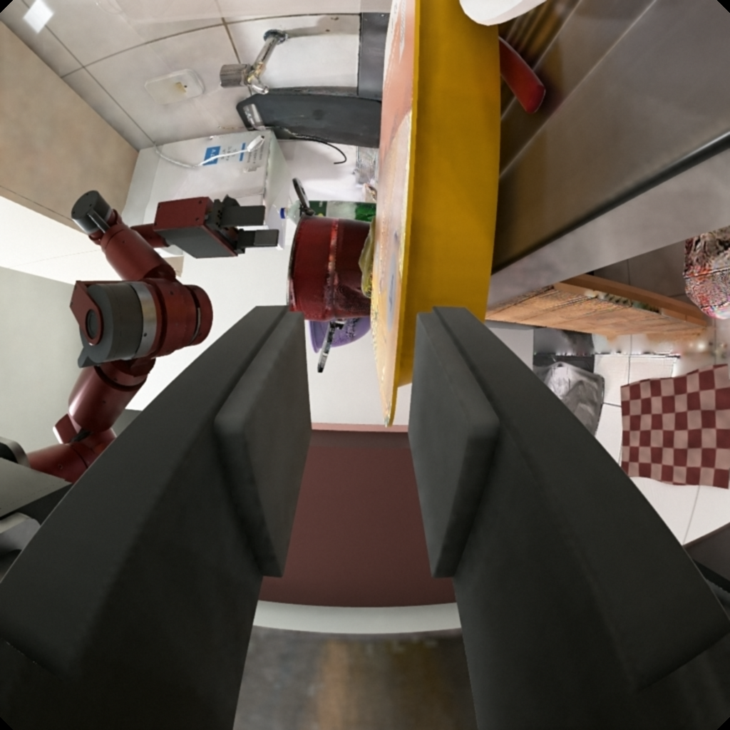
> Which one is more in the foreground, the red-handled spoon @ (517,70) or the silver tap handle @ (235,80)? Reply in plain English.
The nearer one is the red-handled spoon.
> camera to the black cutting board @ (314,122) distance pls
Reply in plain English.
0.654 metres, roughly.
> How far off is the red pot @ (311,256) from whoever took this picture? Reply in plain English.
It's about 0.504 metres away.
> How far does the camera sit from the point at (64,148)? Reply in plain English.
Close to 0.428 metres.
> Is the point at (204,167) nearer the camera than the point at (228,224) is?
no
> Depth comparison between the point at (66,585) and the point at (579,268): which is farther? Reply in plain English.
I think the point at (579,268).
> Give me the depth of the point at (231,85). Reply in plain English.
0.395 metres from the camera.
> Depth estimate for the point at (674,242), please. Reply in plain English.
Depth: 0.063 metres.
